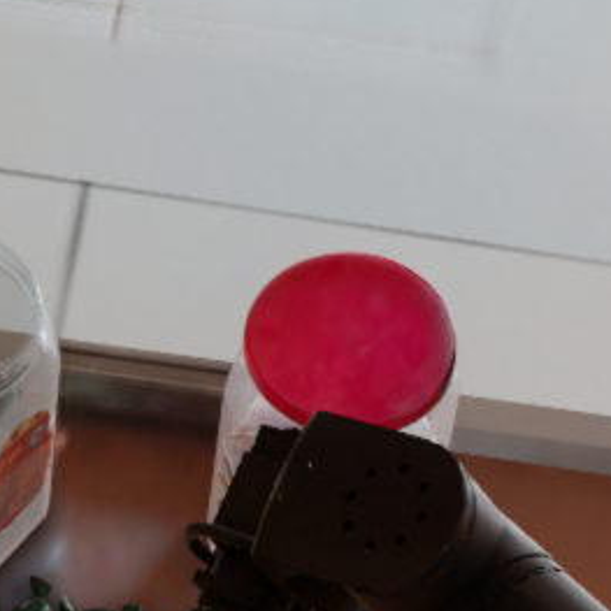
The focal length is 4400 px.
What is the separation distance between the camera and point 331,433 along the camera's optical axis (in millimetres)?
2021

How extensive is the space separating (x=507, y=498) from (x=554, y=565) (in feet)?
1.667

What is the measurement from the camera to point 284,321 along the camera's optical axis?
2.333 metres

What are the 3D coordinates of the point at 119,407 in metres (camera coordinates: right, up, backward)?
(-0.107, -0.059, -2.537)

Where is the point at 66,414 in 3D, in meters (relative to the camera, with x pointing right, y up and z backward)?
(-0.137, -0.063, -2.531)

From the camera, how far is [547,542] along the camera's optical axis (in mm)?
2508

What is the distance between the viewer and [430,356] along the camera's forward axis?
232.9 centimetres

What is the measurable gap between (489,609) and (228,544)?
5.85 inches

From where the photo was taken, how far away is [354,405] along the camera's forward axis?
2.306 metres

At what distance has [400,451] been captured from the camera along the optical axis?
200.3 centimetres

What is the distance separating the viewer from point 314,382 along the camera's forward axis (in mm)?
2312

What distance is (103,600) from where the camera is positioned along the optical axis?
245.9 cm

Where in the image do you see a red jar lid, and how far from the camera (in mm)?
(377, 340), 2332 mm
